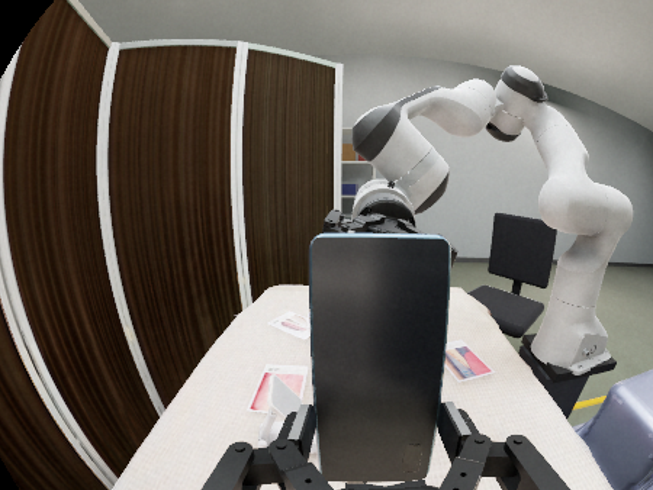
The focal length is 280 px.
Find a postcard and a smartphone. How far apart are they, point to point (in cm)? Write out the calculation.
Postcard: pixel (466, 357), depth ≈ 56.4 cm
Smartphone: pixel (367, 400), depth ≈ 14.5 cm
Offset in the image plane ≈ 25.7 cm
Depth offset = 56.4 − 14.5 = 41.9 cm
Distance = √(offset in the image plane² + depth offset²) = √(25.7² + 41.9²) = 49.2 cm
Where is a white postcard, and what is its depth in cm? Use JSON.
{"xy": [298, 324], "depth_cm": 71.1}
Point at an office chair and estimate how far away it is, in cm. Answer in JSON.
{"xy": [510, 260], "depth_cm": 155.7}
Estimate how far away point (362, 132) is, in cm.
38.9
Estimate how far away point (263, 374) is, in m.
0.502
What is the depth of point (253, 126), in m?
1.021
